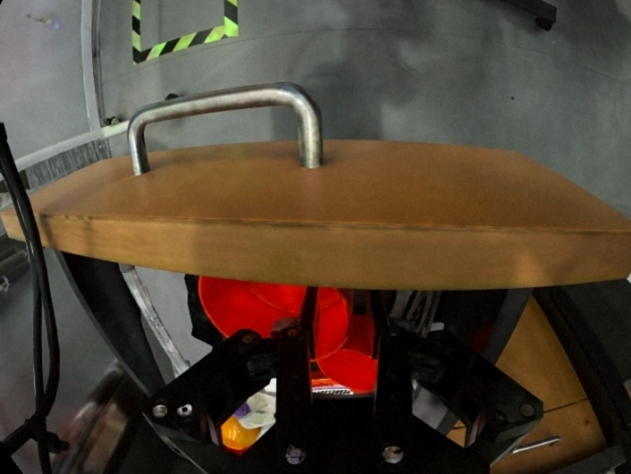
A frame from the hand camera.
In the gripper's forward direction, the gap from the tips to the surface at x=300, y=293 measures 0.031m.
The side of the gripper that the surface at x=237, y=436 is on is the left.
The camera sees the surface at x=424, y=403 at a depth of 0.200m.
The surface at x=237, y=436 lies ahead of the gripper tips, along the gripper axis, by 0.028m.
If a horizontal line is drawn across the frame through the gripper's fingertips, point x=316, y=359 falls below it.
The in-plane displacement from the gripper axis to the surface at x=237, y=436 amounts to 0.130m left and 0.240m down.
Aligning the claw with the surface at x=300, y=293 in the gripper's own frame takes 0.030m left and 0.016m down.
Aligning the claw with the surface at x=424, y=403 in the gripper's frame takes 0.071m right and 0.121m down.
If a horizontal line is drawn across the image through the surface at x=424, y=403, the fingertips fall above it.
